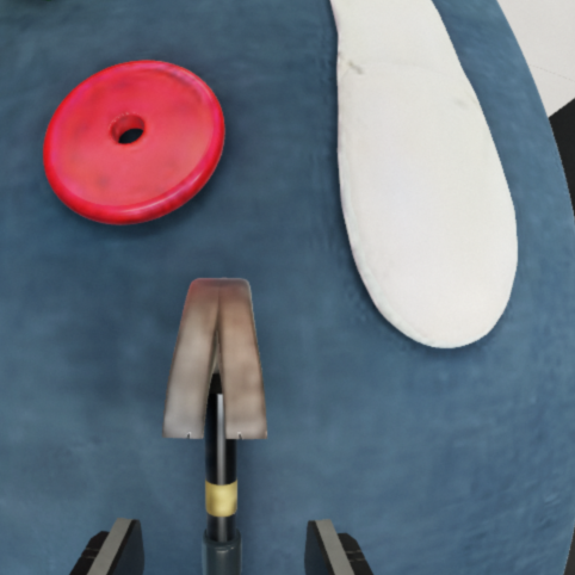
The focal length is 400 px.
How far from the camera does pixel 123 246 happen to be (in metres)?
0.186

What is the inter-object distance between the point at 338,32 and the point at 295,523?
10.96 inches

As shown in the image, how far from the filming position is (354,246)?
0.640 ft

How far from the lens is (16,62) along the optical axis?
0.630 feet

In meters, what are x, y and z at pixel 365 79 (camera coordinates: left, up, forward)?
(-0.046, 0.116, 0.204)

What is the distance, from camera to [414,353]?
7.81 inches

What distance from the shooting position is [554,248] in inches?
8.70

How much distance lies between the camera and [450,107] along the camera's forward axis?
0.675 ft

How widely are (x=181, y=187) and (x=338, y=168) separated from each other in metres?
0.081

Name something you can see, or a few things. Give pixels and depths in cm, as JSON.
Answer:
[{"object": "white shoe insole", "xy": [408, 215], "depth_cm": 19.5}, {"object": "red round disc", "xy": [134, 181], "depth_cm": 17.6}]

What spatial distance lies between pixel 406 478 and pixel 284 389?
8.2cm

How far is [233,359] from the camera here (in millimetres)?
101

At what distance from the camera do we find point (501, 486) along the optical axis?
7.73 inches

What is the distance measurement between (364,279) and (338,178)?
0.055 metres

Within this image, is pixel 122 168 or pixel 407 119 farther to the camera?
pixel 407 119

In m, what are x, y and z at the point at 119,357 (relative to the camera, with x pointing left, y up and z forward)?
(0.080, -0.033, 0.179)

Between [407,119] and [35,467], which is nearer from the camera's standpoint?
[35,467]

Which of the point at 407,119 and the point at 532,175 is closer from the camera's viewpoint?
the point at 407,119
